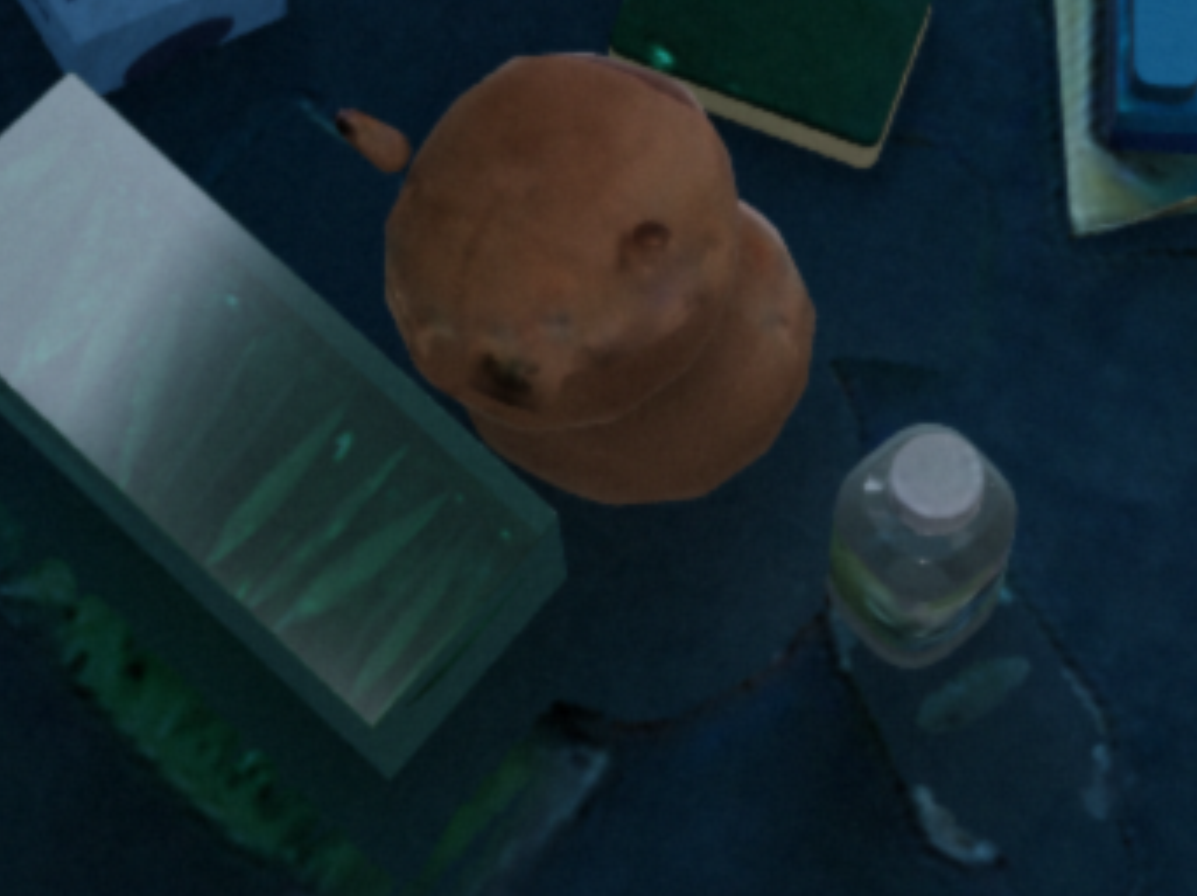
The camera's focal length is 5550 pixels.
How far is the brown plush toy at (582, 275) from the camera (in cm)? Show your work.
Real size ≈ 17.3 cm
Endpoints: (469, 89), (713, 489)
Apparent size = √((713 − 469)² + (489 − 89)²) = 469 px
Depth = focal length × real size / apparent size = 5550 × 17.3 / 469 = 204.7 cm
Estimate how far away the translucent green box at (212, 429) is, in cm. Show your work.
Real size ≈ 11.3 cm
Endpoints: (120, 528), (328, 307)
Apparent size = √((328 − 120)² + (528 − 307)²) = 303 px
Depth = focal length × real size / apparent size = 5550 × 11.3 / 303 = 207.0 cm
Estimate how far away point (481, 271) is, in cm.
195.0
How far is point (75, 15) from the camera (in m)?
2.067
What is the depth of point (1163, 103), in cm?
211.7
